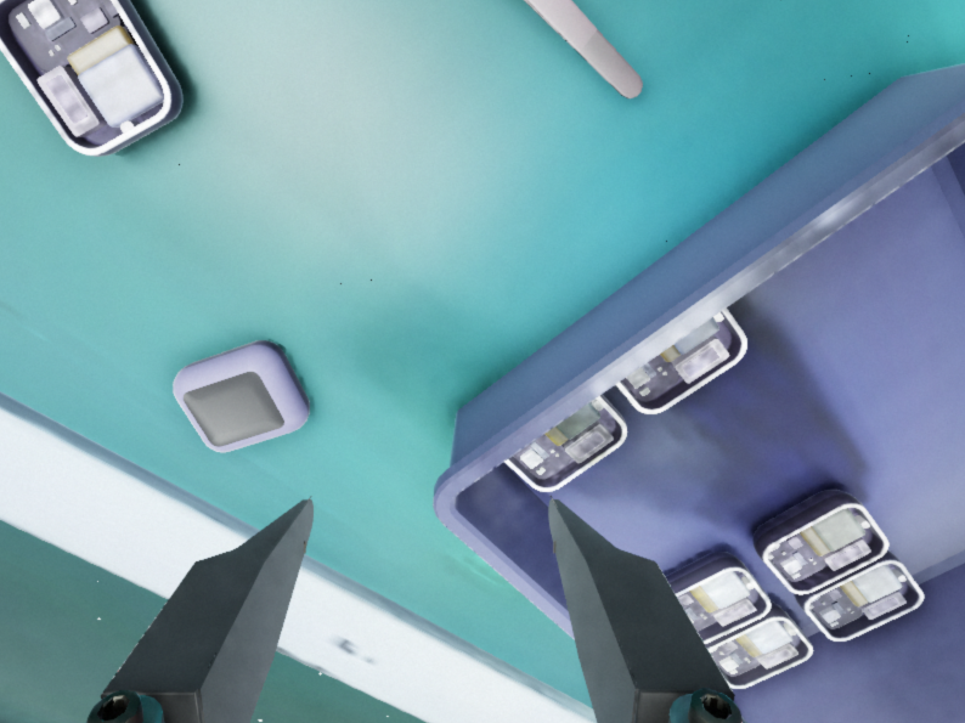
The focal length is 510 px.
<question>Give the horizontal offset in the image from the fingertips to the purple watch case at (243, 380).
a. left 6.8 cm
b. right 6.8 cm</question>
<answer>a</answer>
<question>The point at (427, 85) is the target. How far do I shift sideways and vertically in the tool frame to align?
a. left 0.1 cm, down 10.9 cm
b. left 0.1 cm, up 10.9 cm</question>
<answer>b</answer>
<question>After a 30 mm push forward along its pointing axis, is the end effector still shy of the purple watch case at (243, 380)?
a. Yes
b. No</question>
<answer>a</answer>
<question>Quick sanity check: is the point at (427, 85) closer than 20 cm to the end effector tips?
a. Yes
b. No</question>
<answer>a</answer>
